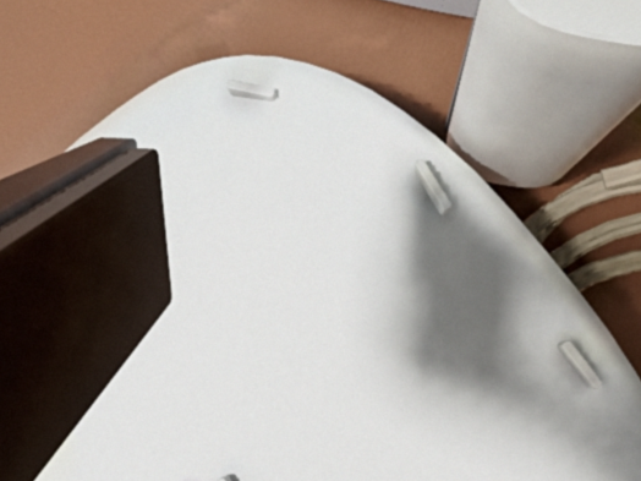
The distance between the camera and the point at column 431, row 323 comes out to 180 mm.
In camera coordinates, the point at column 483, row 138 has a depth of 164 mm.
From where the picture was taken, the point at column 310, row 411 is about 190 mm away.
A straight line from the point at column 107, row 15 to the point at column 196, row 413 would be 113 mm long.
The range from the camera to the point at column 107, row 15 is 222 mm.
Between the point at column 515, row 132 and the point at column 196, row 413, the greater distance from the camera belongs to the point at column 196, row 413.
The point at column 303, row 317 sits 190 mm from the camera.
